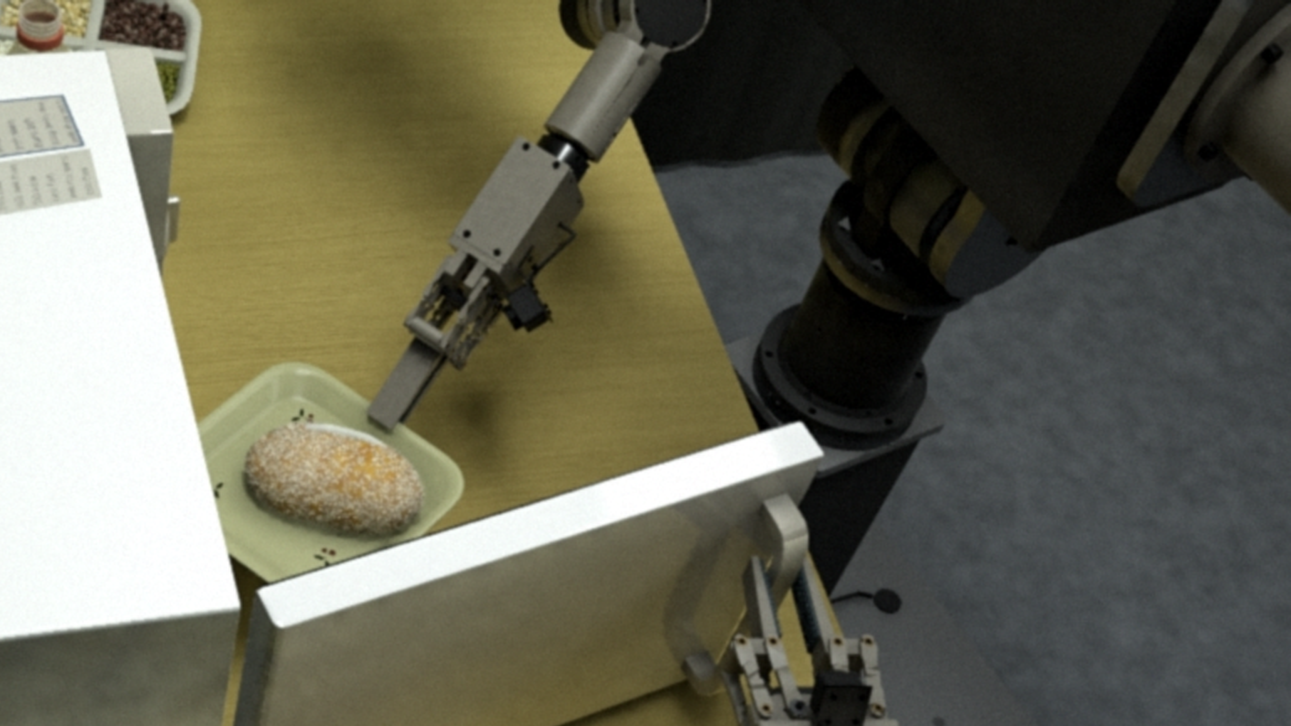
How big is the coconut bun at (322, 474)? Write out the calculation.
Actual size: about 11.1 cm
Edge pixels: (246, 455), (422, 499)
Size in the image = sqrt((422 - 246)^2 + (499 - 455)^2) = 181 px
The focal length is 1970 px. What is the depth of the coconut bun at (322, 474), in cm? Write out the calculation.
Depth = focal length * actual size / size in the image = 1970 * 11.1 / 181 = 120.8 cm
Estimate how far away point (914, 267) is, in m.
1.398
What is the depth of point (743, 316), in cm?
258.0
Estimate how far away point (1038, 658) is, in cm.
231.9
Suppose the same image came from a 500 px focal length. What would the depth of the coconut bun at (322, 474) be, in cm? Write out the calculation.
Depth = focal length * actual size / size in the image = 500 * 11.1 / 181 = 30.7 cm
